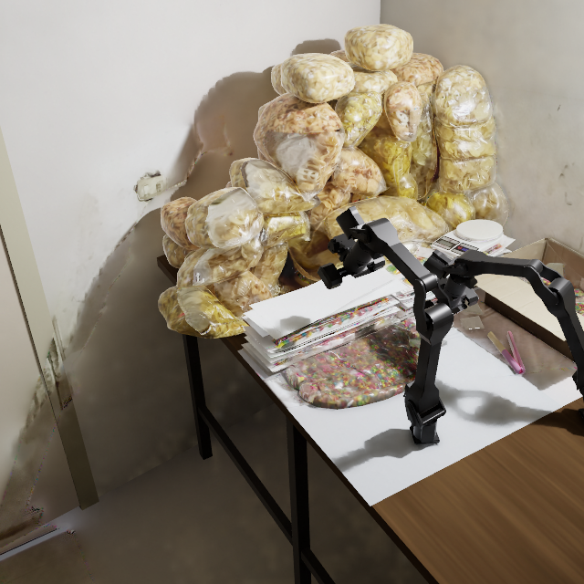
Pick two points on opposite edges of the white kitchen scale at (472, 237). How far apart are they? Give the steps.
True size ≈ 23.0 cm
Edge pixels: (432, 243), (502, 232)
Apparent size = √((502 − 432)² + (243 − 232)²) = 71 px
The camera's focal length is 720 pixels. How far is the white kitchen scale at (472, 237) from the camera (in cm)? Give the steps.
Depth = focal length × true size ÷ apparent size = 720 × 23.0 ÷ 71 = 233.2 cm
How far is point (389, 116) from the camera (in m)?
2.39
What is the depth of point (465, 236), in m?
2.37
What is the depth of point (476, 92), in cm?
243.6
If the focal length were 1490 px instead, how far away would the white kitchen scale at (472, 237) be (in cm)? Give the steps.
Depth = focal length × true size ÷ apparent size = 1490 × 23.0 ÷ 71 = 482.7 cm
